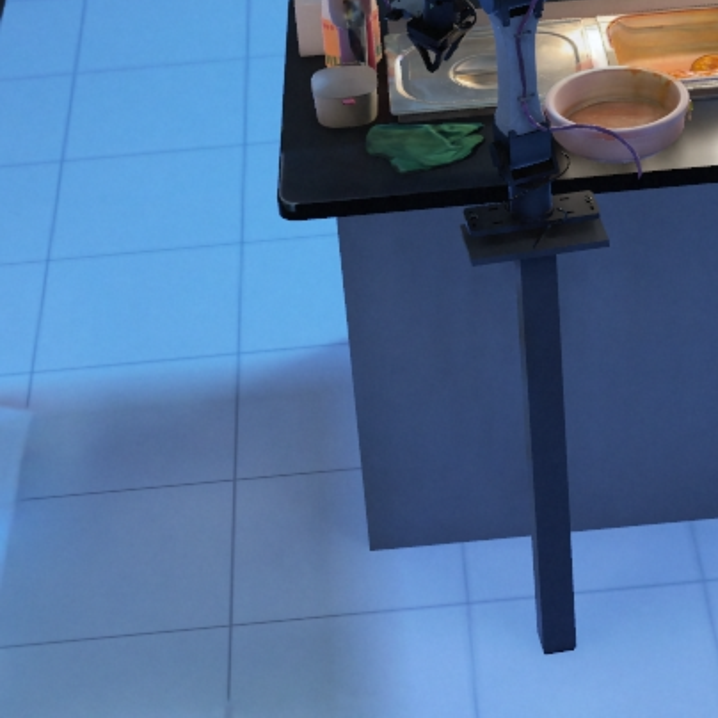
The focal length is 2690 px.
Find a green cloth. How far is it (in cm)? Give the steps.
Pixel: (427, 143)
Edge pixels: (366, 149), (478, 149)
Size in the image = 478 - 366 = 112 px
True size ≈ 18.0 cm
Depth = focal length * true size / size in the image = 2690 * 18.0 / 112 = 432.3 cm
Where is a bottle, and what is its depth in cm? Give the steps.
Pixel: (342, 9)
Edge pixels: (332, 22), (371, 19)
Size in the image = sqrt((371 - 332)^2 + (22 - 19)^2) = 39 px
True size ≈ 6.3 cm
Depth = focal length * true size / size in the image = 2690 * 6.3 / 39 = 434.5 cm
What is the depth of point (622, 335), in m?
4.523
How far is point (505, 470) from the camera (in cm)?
465.5
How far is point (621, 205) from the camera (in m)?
4.387
